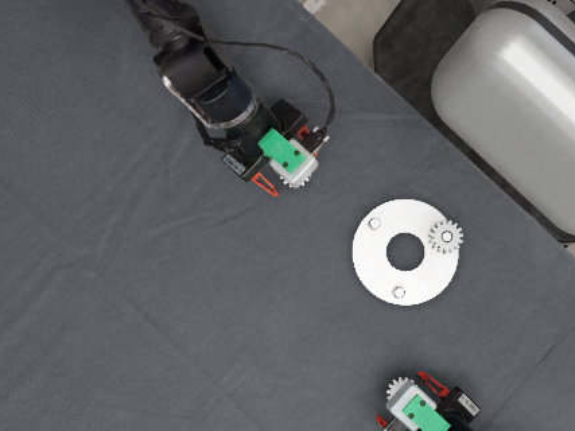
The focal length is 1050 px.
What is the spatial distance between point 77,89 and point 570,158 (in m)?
0.820

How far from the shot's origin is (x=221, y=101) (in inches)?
46.33

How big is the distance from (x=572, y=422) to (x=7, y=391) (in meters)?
0.729

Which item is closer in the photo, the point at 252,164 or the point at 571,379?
the point at 252,164

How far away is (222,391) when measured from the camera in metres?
1.354

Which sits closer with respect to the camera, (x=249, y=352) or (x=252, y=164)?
(x=252, y=164)

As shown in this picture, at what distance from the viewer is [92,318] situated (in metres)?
1.363

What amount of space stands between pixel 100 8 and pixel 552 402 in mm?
785

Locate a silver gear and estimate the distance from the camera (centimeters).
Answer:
[445,224], 133.5 centimeters

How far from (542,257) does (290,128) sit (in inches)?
14.95

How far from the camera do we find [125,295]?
1.365 m

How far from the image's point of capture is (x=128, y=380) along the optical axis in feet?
4.448

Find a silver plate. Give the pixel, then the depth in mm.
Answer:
[380,284], 1355 mm

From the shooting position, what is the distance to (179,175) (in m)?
1.378

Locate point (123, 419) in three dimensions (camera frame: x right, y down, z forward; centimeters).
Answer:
(-21.2, 26.3, 135.2)

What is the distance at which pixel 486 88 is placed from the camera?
2.433ft

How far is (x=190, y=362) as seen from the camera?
135.7 cm

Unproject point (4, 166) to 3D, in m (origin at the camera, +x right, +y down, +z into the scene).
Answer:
(-0.372, -0.065, 1.381)
